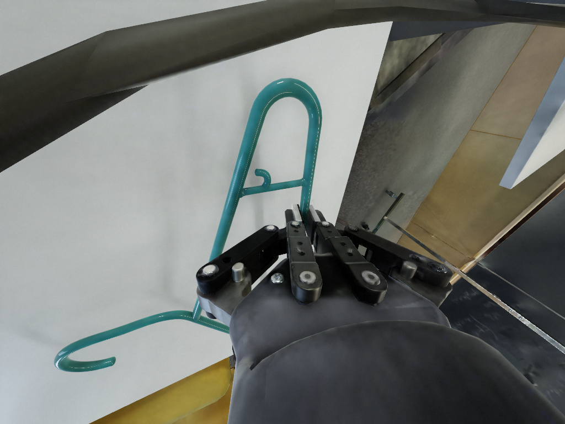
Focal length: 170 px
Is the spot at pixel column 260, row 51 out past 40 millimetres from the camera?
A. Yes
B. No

A.

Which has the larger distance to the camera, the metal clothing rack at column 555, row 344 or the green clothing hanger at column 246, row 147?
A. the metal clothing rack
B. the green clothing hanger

A.

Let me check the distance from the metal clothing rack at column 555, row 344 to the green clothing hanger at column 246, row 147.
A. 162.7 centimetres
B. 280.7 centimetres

A.

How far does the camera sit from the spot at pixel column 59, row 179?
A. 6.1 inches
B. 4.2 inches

B.

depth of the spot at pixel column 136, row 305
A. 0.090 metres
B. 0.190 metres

B.

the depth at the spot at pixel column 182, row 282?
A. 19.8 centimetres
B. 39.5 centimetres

A.

